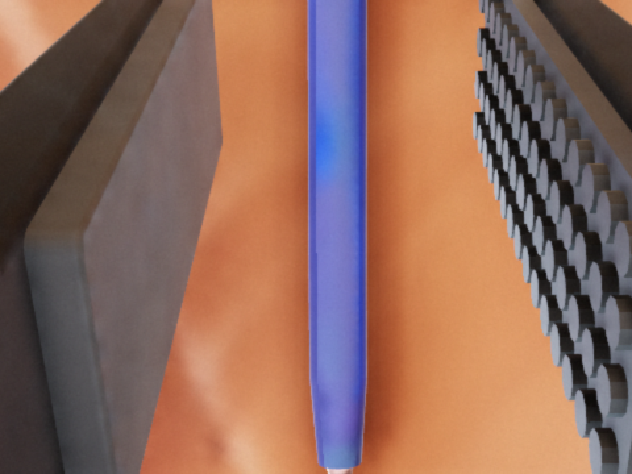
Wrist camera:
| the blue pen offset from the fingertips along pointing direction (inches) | 1.3 |
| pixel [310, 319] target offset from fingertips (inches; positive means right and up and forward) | -0.2, -2.0, +1.1 |
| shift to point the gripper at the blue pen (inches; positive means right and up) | +0.0, -1.3 |
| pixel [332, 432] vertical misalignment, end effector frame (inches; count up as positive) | -2.6 |
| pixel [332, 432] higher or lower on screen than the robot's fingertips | lower |
